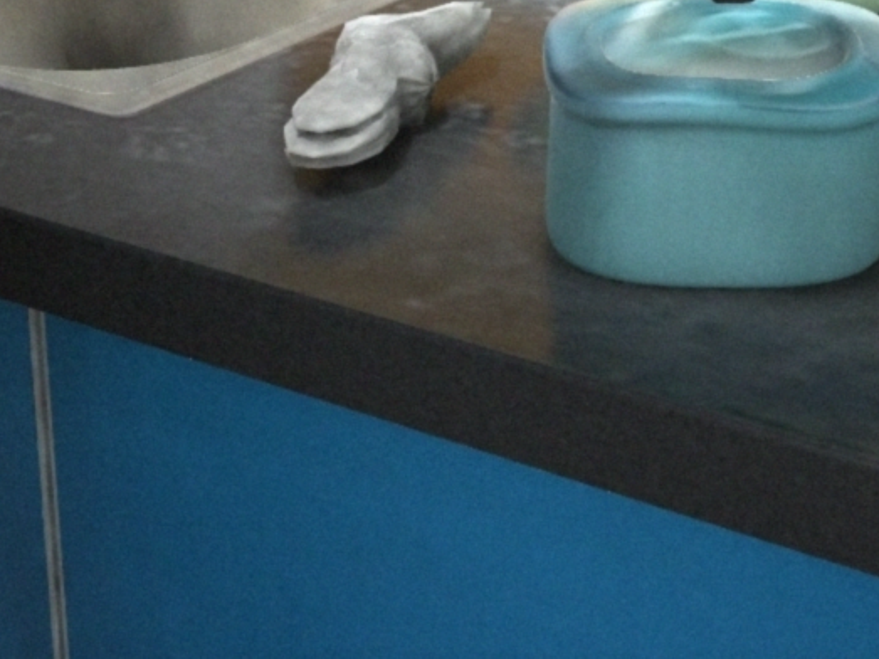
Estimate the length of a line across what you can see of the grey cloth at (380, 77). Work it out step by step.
Actual size ≈ 4.7 cm
Edges: (336, 45), (426, 112)
Size in the image = √((426 - 336)² + (112 - 45)²) = 112 px
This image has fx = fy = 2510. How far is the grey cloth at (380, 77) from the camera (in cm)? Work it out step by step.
Distance = focal length × actual size / size in the image = 2510 × 4.7 / 112 = 105.3 cm
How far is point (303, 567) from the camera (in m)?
0.96
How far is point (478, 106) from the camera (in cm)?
107.4
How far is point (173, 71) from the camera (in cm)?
114.2
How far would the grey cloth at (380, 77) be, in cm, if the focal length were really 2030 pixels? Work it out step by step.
Distance = focal length × actual size / size in the image = 2030 × 4.7 / 112 = 85.2 cm
